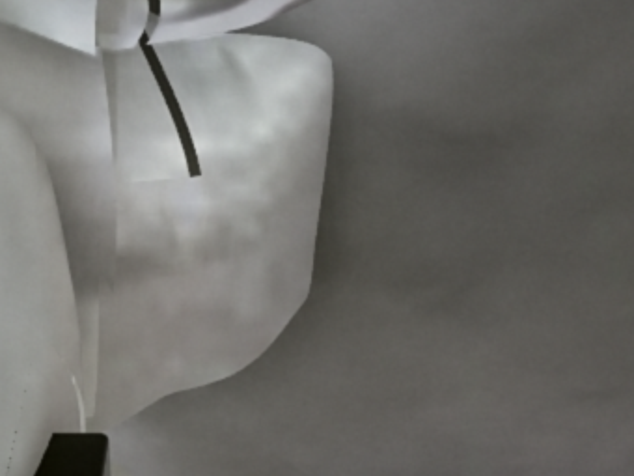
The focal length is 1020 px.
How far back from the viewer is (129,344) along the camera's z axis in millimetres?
142

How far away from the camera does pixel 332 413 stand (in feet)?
0.734

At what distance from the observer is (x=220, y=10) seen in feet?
0.445

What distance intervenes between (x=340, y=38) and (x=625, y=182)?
57 millimetres

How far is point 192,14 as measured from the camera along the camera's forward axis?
133 mm

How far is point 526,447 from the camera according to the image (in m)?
0.234

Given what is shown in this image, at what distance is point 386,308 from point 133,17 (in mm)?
90

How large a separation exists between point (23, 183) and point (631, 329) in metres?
0.133

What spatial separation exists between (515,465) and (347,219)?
0.296 ft

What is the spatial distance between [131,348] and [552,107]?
75 mm

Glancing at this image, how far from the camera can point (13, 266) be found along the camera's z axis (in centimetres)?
10.1

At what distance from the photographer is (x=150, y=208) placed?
0.433 feet

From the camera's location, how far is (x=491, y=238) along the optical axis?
0.604ft

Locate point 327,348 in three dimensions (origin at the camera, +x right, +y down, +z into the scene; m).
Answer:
(0.002, 0.022, 0.207)

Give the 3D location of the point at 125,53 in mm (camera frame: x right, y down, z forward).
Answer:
(-27, -26, 140)

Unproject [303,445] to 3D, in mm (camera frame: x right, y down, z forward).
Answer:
(-3, 47, 233)

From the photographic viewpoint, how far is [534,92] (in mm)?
161

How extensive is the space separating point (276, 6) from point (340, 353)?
0.294ft
